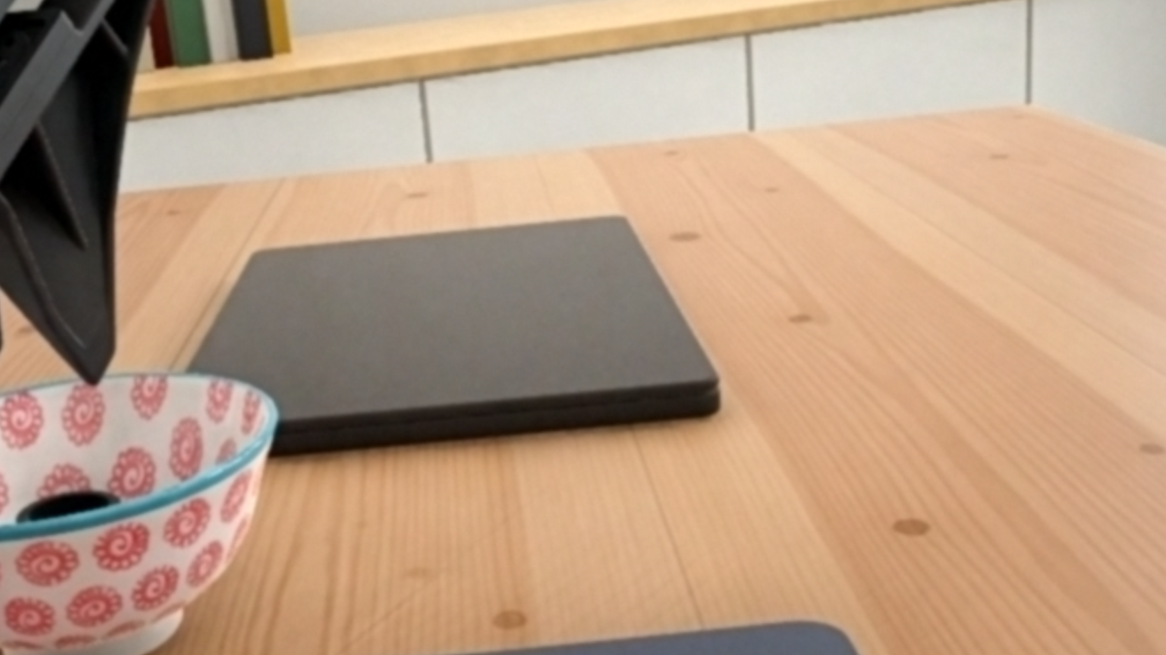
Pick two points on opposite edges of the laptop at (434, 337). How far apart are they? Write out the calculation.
Physical size ≈ 21.1 cm
Opposite edges: (190, 360), (683, 314)
Size in the image = √((683 − 190)² + (360 − 314)²) = 495 px
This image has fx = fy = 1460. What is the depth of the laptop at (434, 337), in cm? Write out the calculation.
Distance from the camera = focal length × physical size ÷ size in the image = 1460 × 21.1 ÷ 495 = 62.2 cm
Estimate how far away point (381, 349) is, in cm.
61.2
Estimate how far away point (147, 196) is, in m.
1.126
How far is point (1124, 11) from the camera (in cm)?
186.4
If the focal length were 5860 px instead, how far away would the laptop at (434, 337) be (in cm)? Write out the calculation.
Distance from the camera = focal length × physical size ÷ size in the image = 5860 × 21.1 ÷ 495 = 249.8 cm
